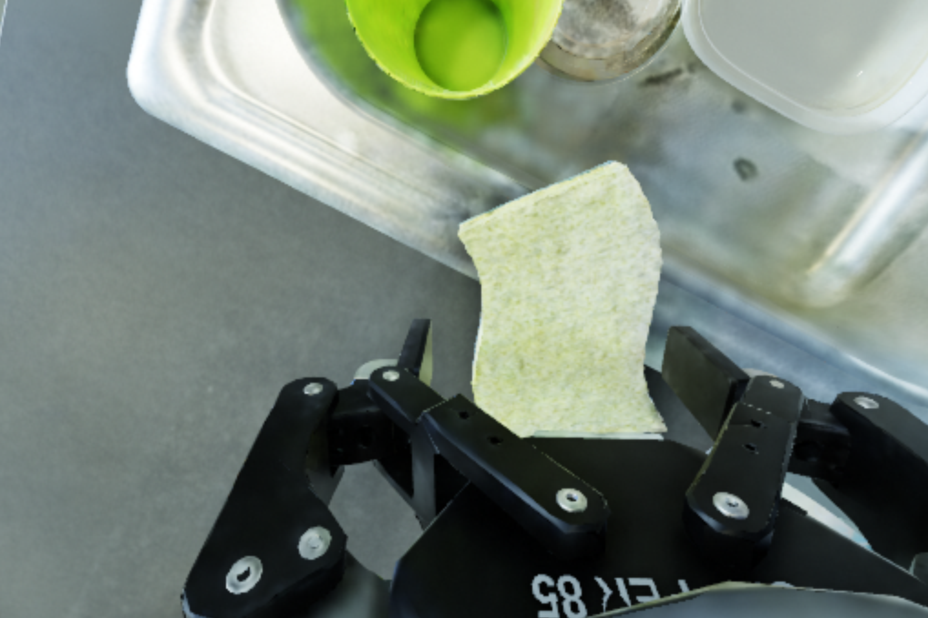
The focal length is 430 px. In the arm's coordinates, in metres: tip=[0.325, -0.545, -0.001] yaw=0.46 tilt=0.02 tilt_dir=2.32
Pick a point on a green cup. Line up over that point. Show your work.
Green cup: at (478, 11)
Going straight down, the gripper lands at: (537, 318)
Offset right in the image ≈ -0.027 m
Offset up in the image ≈ 0.148 m
Image right, in the arm's axes = (cos(yaw), sin(yaw)) = (cos(0.46), sin(0.46)) = (0.896, 0.444)
Image up, in the arm's axes = (-sin(yaw), cos(yaw)) = (-0.444, 0.896)
Move = offset right × image right + offset up × image up = -0.027 × (0.896, 0.444) + 0.148 × (-0.444, 0.896) = (-0.090, 0.121) m
New position = tip + move = (0.325, -0.545) + (-0.090, 0.121) = (0.235, -0.424) m
Length of the move = √((-0.090)² + 0.121²) = 0.151 m
Lined up before the move (within 0.02 m)? 0.151 ≥ 0.02, so no
